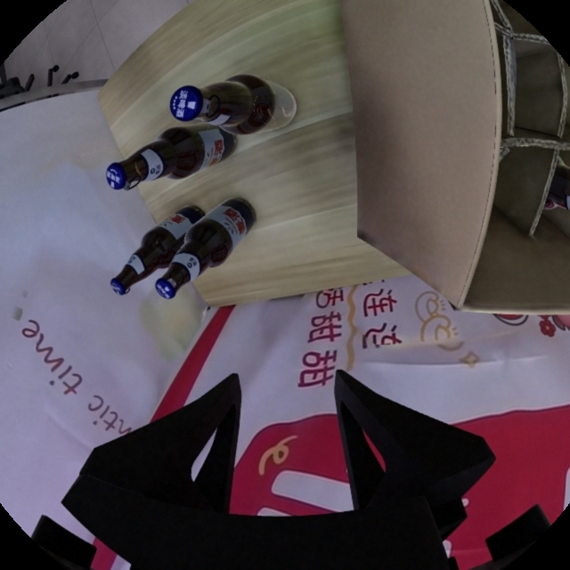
nearer the camera? the surface at (284,169) or the surface at (535,306)
Answer: surface at (535,306)
hey which is further back, the brown beer bottle at pixel (207,233) or the surface at (473,270)
Answer: brown beer bottle at pixel (207,233)
Along the camera's viewing axis, how much farther is the surface at (303,16) than the surface at (365,140)? (Unit: meters) Just the number.
Answer: 0.061
Is the separation between the surface at (516,225) and the camera under 0.1 m? Write 1 for yes and 0 for no.
Answer: 0
How far does the camera sit from the surface at (369,101)? (Unit: meters) Just the number.
Answer: 0.114
